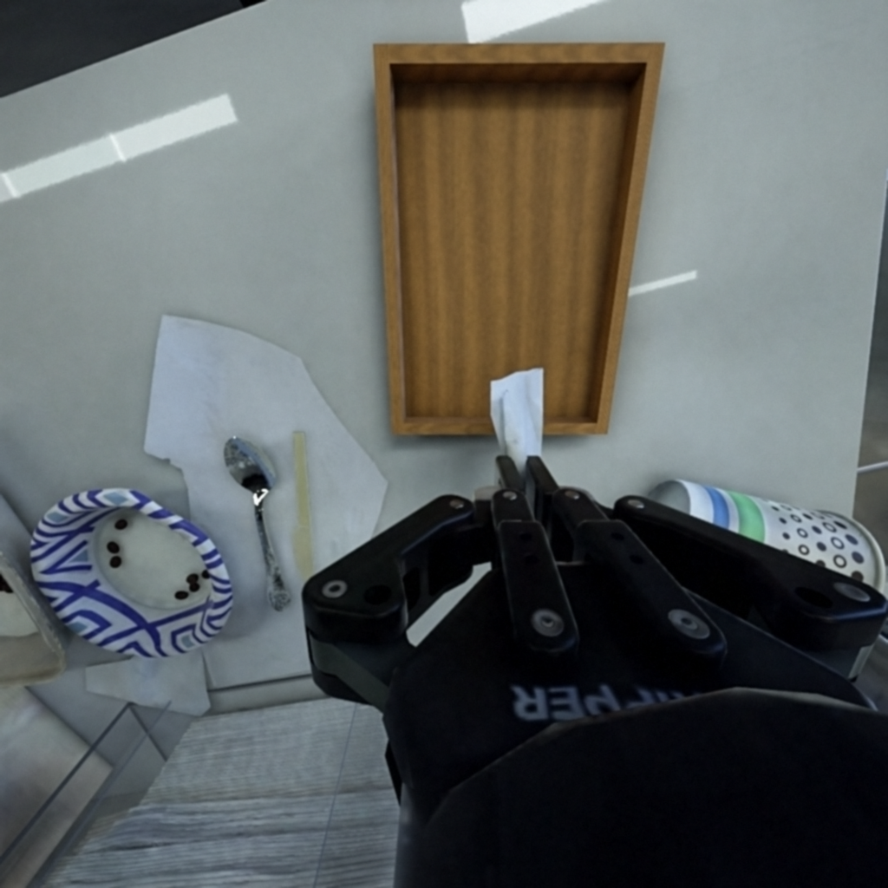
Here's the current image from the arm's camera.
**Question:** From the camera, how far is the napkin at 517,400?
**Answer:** About 18.2 cm from the camera.

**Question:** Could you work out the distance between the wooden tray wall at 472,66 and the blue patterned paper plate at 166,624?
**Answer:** Close to 45.5 cm.

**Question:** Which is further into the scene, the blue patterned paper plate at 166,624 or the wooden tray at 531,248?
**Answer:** Probably the blue patterned paper plate.

